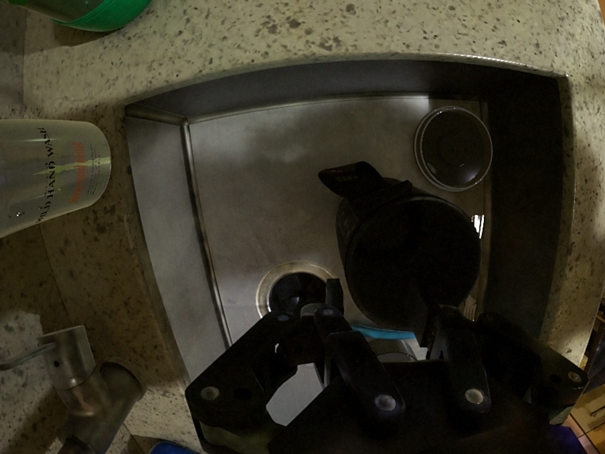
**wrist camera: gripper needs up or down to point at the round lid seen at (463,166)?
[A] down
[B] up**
B

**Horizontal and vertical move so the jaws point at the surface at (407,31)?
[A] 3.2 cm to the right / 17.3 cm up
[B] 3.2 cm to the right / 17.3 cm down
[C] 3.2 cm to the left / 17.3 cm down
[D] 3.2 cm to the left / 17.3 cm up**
A

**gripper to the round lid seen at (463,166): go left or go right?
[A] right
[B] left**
A

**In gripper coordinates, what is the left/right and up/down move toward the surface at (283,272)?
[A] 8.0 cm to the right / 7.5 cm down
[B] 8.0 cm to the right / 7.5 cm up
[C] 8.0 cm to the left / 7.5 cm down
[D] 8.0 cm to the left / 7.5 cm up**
C

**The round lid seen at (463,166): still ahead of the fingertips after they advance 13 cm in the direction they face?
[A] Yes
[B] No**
A

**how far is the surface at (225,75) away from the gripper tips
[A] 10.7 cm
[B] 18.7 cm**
B

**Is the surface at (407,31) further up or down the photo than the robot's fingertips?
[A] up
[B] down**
A

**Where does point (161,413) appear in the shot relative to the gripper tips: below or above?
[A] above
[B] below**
B

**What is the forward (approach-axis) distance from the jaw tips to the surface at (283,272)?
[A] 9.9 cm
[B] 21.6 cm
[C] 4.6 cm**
B

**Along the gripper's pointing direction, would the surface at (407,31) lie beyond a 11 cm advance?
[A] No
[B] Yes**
A

